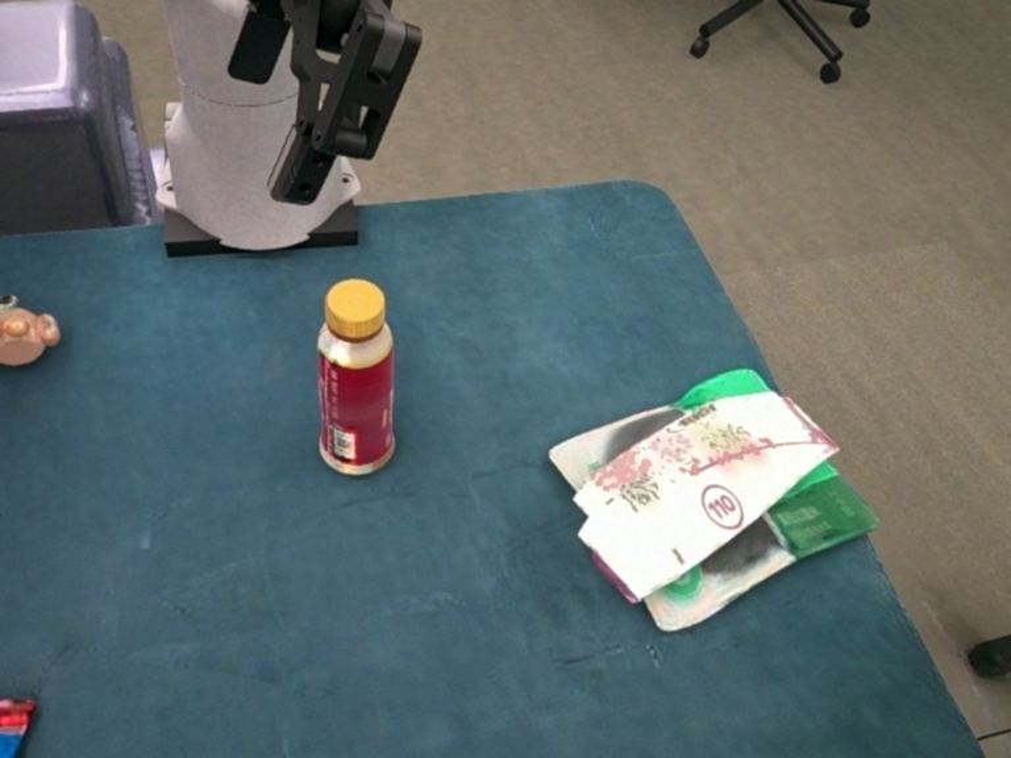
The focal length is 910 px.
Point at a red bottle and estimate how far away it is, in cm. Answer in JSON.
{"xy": [346, 370], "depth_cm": 60.5}
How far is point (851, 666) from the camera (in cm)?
64.9
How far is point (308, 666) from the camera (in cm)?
60.4
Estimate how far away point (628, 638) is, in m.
0.642
